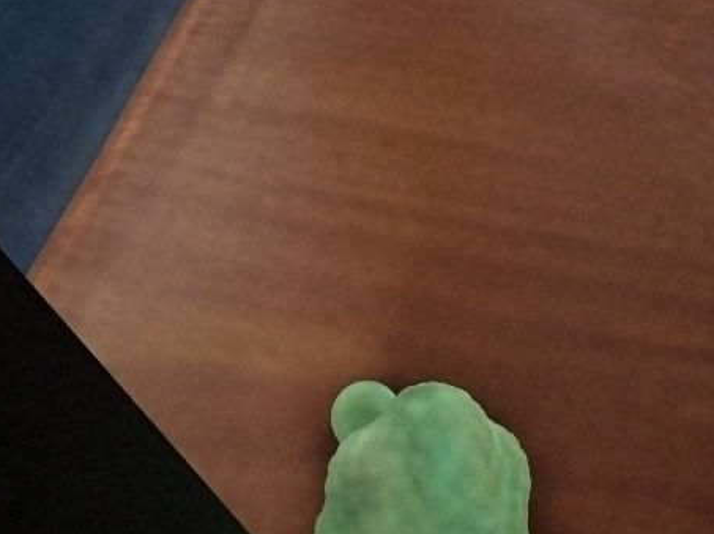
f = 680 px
Looking through the camera, the point at (563, 285) is about 13.7 cm away.
The distance between the lens and the point at (306, 76) is 17.1 cm.
Looking through the camera, the point at (618, 501) is about 11.3 cm away.
Depth-wise, the point at (517, 174) exceeds the point at (199, 452) by 3.2 cm.
The camera sees the point at (259, 92) at a depth of 16.9 cm.
